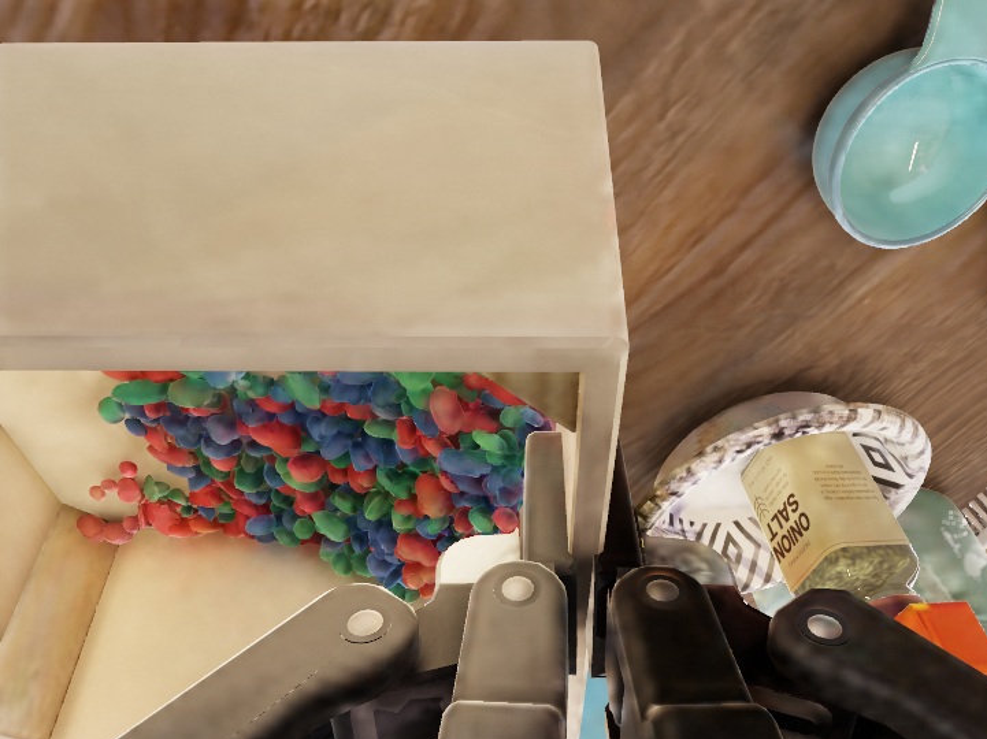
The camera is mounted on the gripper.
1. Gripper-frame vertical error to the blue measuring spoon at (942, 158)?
You'd move 0.018m up.
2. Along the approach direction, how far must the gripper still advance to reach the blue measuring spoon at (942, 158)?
0.166m from the fingertips.
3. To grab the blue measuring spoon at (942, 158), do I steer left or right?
I'm going with right.
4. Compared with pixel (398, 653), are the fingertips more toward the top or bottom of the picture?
The fingertips are closer to the top edge than pixel (398, 653).
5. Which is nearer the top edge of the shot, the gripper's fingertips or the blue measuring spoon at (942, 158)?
The blue measuring spoon at (942, 158) is closer to the top edge than the gripper's fingertips.
